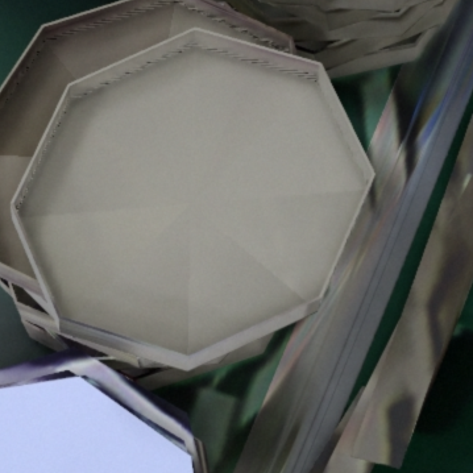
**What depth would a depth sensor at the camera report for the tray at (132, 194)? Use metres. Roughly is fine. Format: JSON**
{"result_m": 2.4}

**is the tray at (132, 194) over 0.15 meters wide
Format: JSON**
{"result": true}

